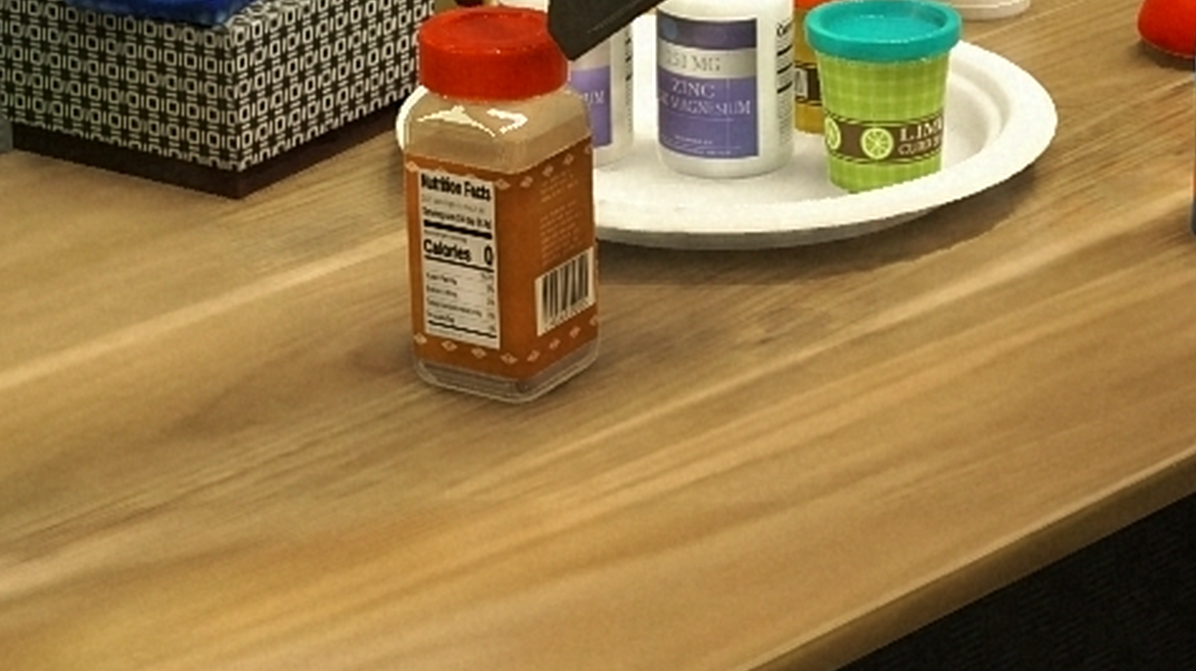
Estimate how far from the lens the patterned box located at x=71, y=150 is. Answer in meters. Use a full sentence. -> The patterned box located at x=71, y=150 is at a depth of 1.35 meters.
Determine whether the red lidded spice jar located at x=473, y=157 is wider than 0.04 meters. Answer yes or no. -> Yes
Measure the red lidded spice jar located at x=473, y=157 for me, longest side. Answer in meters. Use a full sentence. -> The longest side of the red lidded spice jar located at x=473, y=157 is approximately 0.09 meters.
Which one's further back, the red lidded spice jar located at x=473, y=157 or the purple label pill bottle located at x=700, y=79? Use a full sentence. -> Between the red lidded spice jar located at x=473, y=157 and the purple label pill bottle located at x=700, y=79, the object deeper in the scene is the purple label pill bottle.
